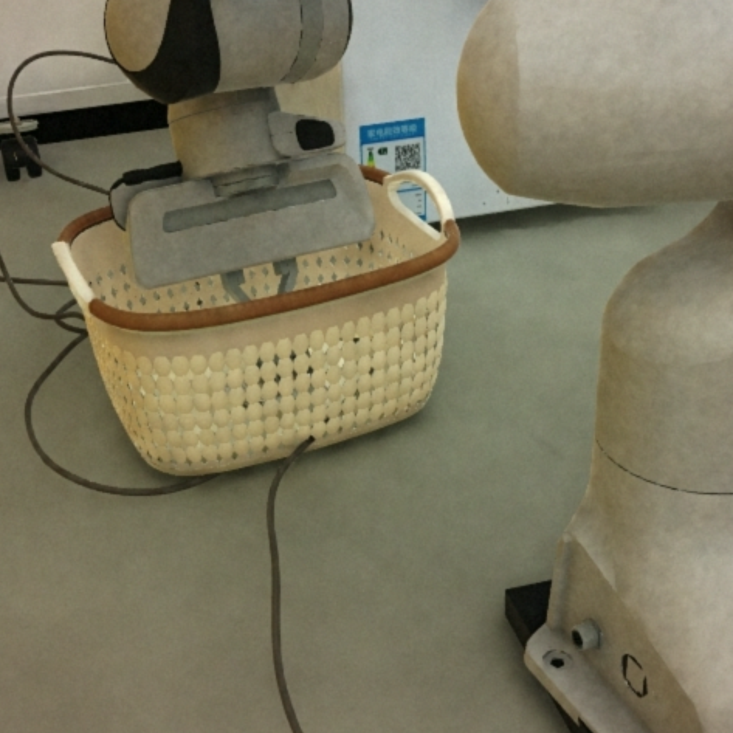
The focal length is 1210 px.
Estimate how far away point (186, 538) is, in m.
0.852
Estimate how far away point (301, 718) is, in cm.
69.9
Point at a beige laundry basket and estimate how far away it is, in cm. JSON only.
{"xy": [200, 391], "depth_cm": 85.3}
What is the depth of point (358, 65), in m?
1.133
